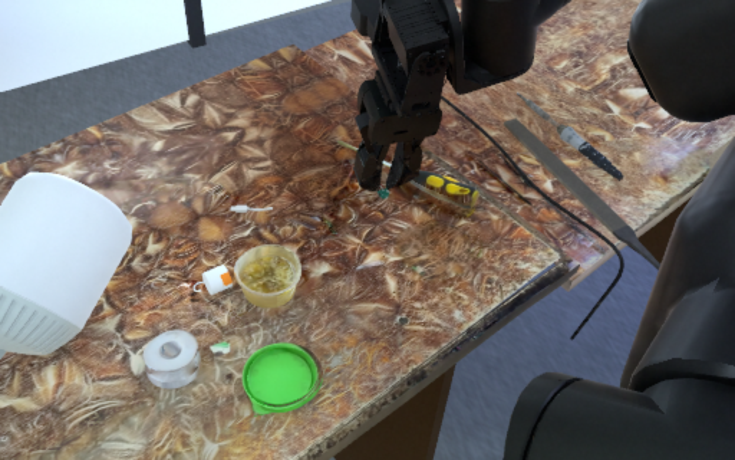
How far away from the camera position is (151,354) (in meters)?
0.748

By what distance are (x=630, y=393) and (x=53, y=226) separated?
55.8 cm

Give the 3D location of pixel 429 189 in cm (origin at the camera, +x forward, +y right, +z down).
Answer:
(95.3, 7.8, -5.1)

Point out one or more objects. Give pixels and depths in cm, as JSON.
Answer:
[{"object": "white spool", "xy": [183, 360], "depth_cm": 74.5}, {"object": "grey flat metal file", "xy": [573, 184], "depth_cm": 102.2}, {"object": "green round lid", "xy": [282, 364], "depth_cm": 77.8}]

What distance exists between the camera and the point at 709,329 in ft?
1.122

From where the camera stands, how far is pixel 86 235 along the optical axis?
726 millimetres

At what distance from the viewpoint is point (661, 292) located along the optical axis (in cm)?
42.0

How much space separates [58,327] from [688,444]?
1.938ft

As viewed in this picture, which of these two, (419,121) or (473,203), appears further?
(473,203)

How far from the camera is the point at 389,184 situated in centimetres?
94.7

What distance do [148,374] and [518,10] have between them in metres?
0.499

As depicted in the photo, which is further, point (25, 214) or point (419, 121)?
point (419, 121)

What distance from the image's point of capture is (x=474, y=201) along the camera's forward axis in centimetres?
94.2

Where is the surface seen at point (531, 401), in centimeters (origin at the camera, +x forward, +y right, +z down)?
(35.2, 7.6, 8.0)

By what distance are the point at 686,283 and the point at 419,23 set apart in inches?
16.21

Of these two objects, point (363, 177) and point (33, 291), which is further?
point (363, 177)

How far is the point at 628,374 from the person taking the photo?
480 mm

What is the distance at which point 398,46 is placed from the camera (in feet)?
2.400
